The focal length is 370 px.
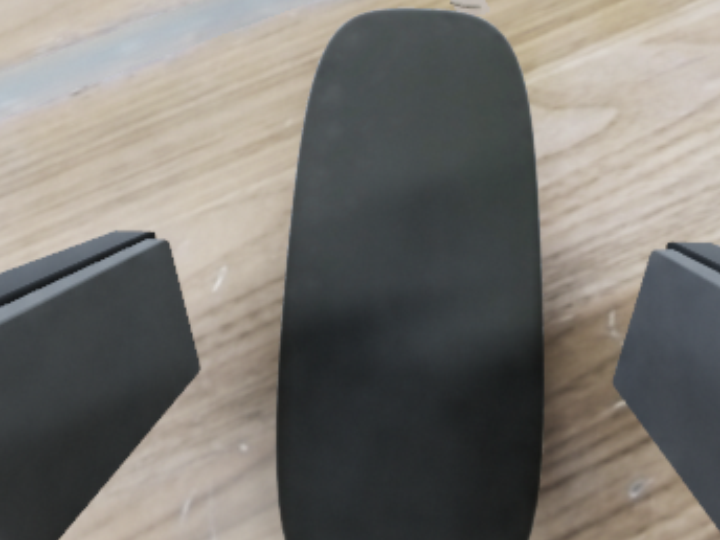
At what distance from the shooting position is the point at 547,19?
0.139m

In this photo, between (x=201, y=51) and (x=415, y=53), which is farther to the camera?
(x=201, y=51)

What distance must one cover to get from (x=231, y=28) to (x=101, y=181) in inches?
3.03

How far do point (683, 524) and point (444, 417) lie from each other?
0.088m

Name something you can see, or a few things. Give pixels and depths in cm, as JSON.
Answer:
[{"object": "black elongated rounded slab", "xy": [400, 461], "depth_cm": 8.0}]

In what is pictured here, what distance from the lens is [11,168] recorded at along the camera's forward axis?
156mm

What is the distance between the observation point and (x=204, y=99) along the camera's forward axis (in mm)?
151

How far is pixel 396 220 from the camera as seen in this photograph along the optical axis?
89mm

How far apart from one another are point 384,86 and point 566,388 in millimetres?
104

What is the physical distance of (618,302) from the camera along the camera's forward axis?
113 mm

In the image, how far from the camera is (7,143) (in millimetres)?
158

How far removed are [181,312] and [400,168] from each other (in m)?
0.058

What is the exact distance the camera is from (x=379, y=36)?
0.109 metres

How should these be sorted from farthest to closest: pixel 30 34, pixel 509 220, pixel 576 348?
pixel 30 34, pixel 576 348, pixel 509 220

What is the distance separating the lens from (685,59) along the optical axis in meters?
0.128

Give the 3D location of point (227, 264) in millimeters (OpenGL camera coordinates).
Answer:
(-44, 2, -135)

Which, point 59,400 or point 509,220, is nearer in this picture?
point 59,400

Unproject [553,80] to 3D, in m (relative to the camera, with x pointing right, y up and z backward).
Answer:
(0.073, 0.070, -0.133)
